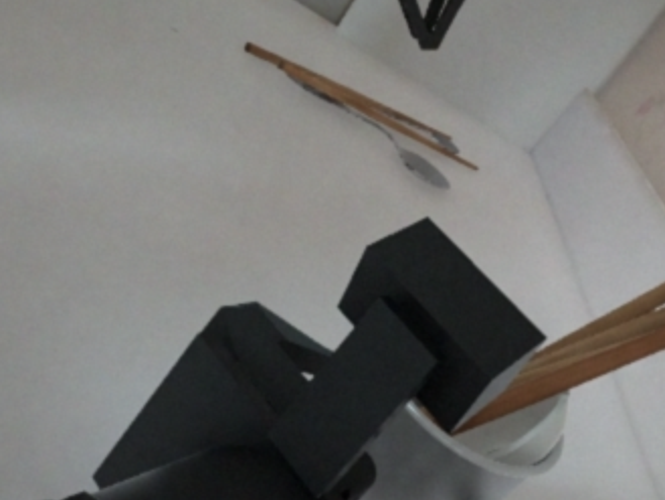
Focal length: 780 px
Query: What is the depth value of the large silver spoon at (417, 164), in centimetres? Round it. Return JSON.
Result: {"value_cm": 69}
Query: What's the distance to the spot at (482, 278) from the camera position, in centimetres? Round it. Return JSON.
Result: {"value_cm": 19}
Query: depth of the spot at (459, 296)
Measure in centimetres. Round it. Return JSON.
Result: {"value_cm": 18}
Query: Need the farther of the spot at (178, 373) and the spot at (350, 440) from the camera. Return JSON.
Result: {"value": "spot at (178, 373)"}
Query: is the spot at (403, 318) further away than 7 cm from cam
Return JSON.
Result: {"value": true}
Query: The large silver spoon at (417, 164) to the spot at (350, 440), how far, in centimetres? Round it. Return JSON.
Result: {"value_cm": 52}
Query: Distance of the spot at (478, 369) from the lens, in centimetres? Round it. Return JSON.
Result: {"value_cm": 17}
Query: I'd like to know the distance between the spot at (459, 296) and the spot at (478, 369). Measure in centimetres. Round it. Return JSON.
Result: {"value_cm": 2}
